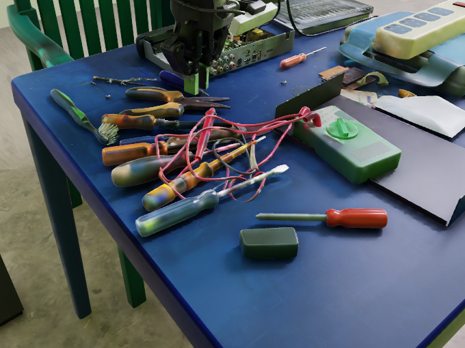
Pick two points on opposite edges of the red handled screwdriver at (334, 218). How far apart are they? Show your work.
Real span: about 13.5 cm
Endpoints: (257, 218), (387, 218)
Span in the image = 387 - 257 = 130 px
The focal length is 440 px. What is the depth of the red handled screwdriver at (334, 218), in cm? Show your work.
Depth = focal length * real span / span in the image = 440 * 13.5 / 130 = 45.7 cm
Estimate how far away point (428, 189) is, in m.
0.509
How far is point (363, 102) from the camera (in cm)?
68.2
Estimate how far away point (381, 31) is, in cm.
70.2
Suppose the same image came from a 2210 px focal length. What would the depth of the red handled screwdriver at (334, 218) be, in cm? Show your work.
Depth = focal length * real span / span in the image = 2210 * 13.5 / 130 = 229.5 cm
